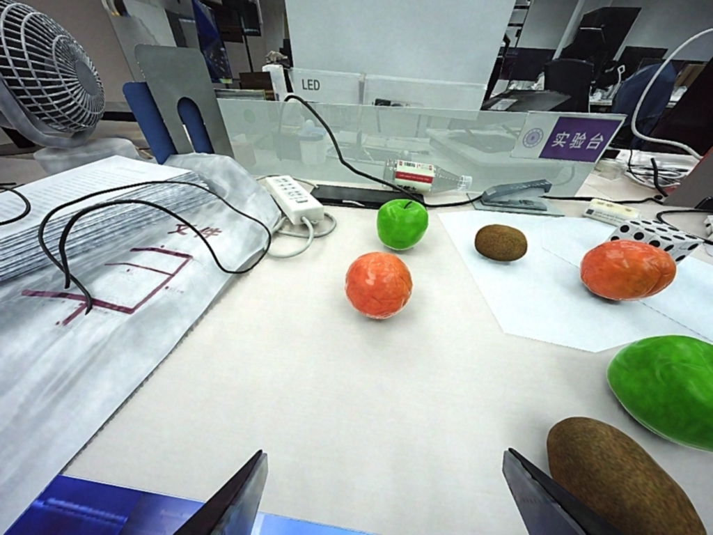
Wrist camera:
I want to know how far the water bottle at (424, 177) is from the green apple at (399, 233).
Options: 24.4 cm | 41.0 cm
24.4 cm
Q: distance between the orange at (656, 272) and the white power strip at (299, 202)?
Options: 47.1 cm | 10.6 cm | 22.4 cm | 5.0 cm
47.1 cm
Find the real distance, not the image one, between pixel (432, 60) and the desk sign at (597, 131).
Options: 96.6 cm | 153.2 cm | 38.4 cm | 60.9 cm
38.4 cm
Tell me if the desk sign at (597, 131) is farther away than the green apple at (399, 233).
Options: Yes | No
Yes
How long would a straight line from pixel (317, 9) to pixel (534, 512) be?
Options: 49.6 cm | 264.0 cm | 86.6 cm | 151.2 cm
86.6 cm
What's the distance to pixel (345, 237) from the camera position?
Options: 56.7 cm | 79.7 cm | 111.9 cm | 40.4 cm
40.4 cm
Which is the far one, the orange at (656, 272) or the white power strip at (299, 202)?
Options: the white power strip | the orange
the white power strip
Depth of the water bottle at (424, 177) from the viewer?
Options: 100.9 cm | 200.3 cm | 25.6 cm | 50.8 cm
50.8 cm
